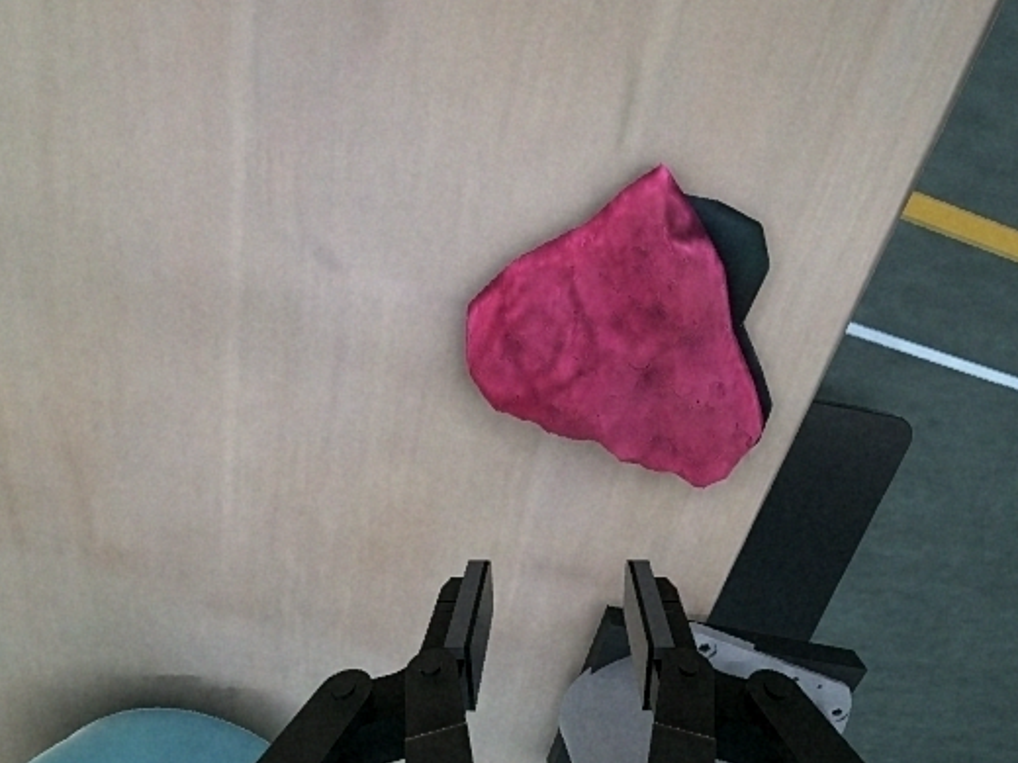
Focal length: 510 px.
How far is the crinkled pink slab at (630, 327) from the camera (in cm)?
26.4
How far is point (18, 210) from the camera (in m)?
0.254
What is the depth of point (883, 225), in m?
0.276
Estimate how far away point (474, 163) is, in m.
0.255
